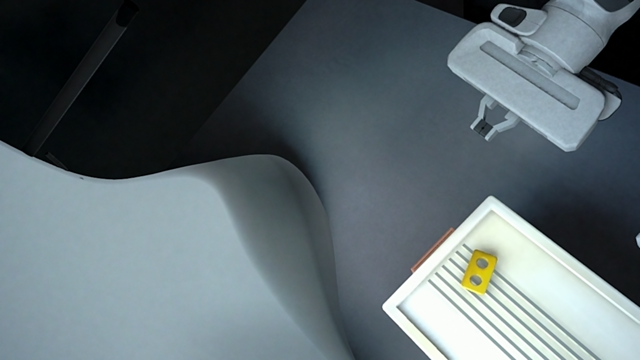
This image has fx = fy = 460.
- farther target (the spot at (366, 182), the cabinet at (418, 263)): spot at (366, 182)
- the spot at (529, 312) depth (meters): 0.489
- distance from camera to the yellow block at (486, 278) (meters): 0.499
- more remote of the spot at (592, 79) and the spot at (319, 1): spot at (319, 1)
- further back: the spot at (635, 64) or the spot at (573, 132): spot at (635, 64)
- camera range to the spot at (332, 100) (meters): 0.854
